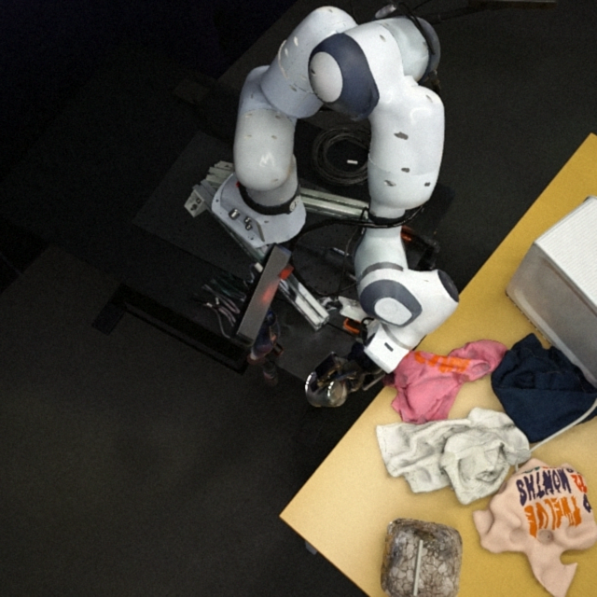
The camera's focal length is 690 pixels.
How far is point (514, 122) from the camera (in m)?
2.71
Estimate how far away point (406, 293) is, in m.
1.18
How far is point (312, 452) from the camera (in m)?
2.23
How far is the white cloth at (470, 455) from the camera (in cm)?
145.2
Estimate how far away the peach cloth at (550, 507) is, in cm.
139.4
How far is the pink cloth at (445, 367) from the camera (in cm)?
155.7
